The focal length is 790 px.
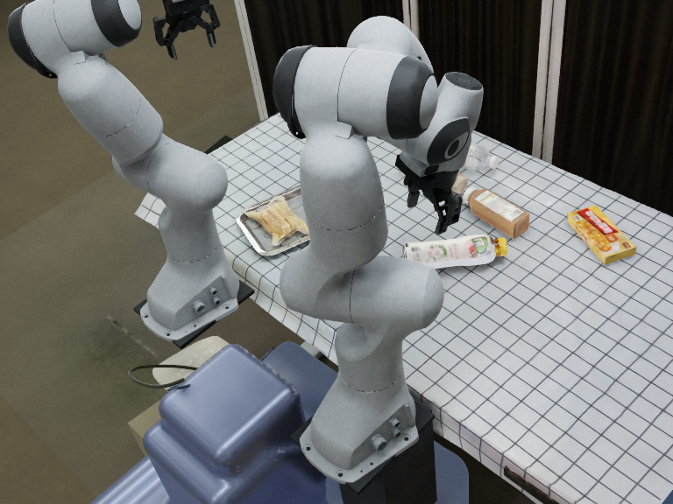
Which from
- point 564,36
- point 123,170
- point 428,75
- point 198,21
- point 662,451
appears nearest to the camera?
point 428,75

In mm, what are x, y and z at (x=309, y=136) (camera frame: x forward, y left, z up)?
(1024, 35, 149)

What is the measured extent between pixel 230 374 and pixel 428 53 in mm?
1453

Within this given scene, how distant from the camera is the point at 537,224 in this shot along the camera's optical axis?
1765 mm

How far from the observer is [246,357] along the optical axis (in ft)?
5.085

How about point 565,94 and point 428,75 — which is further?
point 565,94

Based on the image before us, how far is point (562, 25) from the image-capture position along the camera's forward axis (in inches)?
82.16

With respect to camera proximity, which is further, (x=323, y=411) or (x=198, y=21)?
(x=198, y=21)

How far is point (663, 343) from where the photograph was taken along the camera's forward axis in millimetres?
1493

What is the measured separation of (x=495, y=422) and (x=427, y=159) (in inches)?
18.98

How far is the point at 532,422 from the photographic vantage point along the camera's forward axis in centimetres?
140.4

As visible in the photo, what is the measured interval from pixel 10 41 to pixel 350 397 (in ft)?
2.630

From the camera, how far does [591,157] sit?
2.370m

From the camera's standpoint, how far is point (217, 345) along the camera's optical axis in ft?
7.048

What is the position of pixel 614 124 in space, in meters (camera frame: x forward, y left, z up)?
(2.276, -0.798, 0.366)

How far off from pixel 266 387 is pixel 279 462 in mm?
145

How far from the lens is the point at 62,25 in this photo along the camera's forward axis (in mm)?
1228
